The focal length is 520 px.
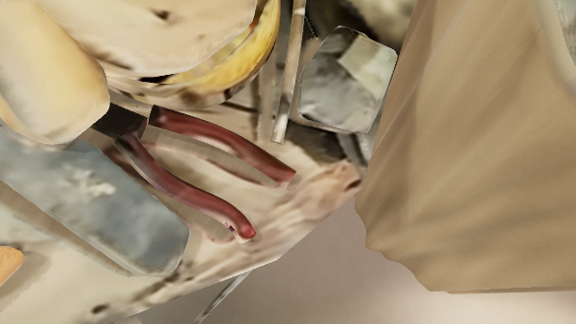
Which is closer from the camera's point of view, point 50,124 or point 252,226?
point 50,124

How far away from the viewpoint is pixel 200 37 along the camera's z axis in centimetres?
32.7

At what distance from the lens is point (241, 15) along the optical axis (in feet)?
1.12

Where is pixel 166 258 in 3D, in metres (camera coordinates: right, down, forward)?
(-0.084, 0.067, 0.355)

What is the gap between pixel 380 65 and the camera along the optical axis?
0.41 metres

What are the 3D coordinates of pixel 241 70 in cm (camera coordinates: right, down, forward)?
(-3.5, -6.9, 39.0)

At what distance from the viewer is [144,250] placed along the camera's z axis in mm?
354

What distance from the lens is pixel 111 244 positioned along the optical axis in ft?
1.16

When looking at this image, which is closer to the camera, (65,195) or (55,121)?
(55,121)

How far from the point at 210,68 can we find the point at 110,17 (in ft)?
0.33

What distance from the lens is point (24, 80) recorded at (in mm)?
308

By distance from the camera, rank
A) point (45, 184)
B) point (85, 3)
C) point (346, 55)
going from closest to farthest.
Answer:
point (85, 3) → point (45, 184) → point (346, 55)

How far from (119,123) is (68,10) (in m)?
0.09

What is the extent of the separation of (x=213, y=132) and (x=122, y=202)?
3.19 inches

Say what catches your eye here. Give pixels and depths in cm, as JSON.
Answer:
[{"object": "flat rounded block", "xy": [329, 97], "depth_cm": 40.0}, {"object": "red handled pliers", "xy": [123, 124], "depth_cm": 36.4}]

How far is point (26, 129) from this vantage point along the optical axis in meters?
0.33

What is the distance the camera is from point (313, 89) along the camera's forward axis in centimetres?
39.9

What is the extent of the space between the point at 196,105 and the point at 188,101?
1.0 centimetres
